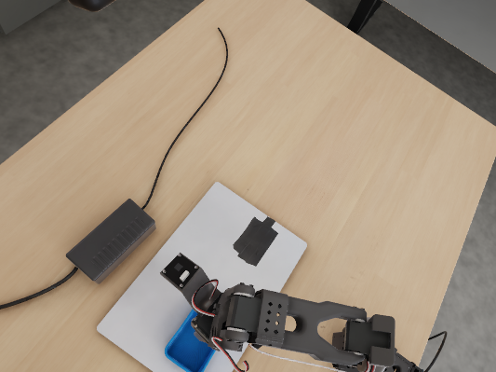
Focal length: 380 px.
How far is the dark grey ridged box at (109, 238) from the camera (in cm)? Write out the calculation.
Real size ≈ 6.4 cm
Edges: (97, 225), (127, 256)
Apparent size = √((127 − 97)² + (256 − 225)²) = 43 px
Distance = focal length × real size / apparent size = 380 × 6.4 / 43 = 56.6 cm
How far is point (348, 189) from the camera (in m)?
0.747
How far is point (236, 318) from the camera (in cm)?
36.5
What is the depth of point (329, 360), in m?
0.387
